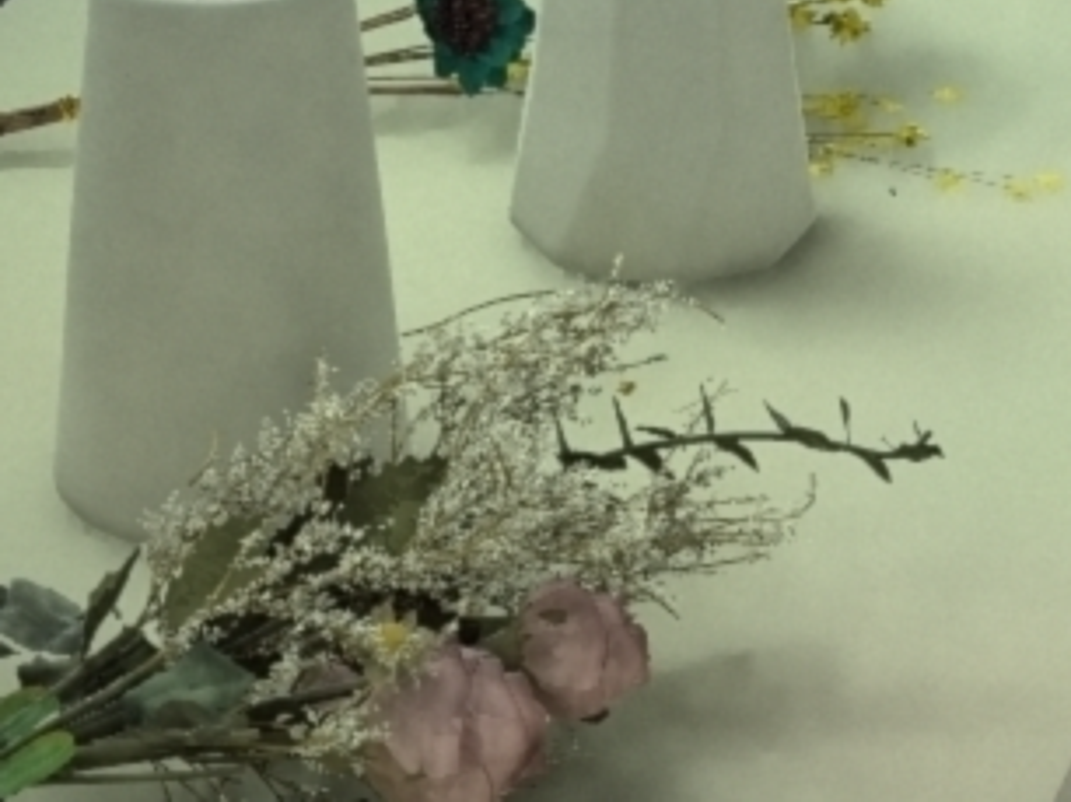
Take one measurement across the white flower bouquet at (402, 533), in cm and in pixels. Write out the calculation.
Real size ~ 9.2 cm
Endpoints: (305, 403), (570, 756)
Size in the image = sqrt((570 - 305)**2 + (756 - 403)**2) = 441 px
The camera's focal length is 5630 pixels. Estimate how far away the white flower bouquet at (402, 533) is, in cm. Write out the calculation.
Distance = focal length * real size / size in the image = 5630 * 9.2 / 441 = 117.5 cm
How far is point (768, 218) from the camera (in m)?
1.403
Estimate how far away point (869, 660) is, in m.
1.216
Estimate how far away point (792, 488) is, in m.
1.293
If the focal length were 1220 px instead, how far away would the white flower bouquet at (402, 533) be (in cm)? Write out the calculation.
Distance = focal length * real size / size in the image = 1220 * 9.2 / 441 = 25.5 cm
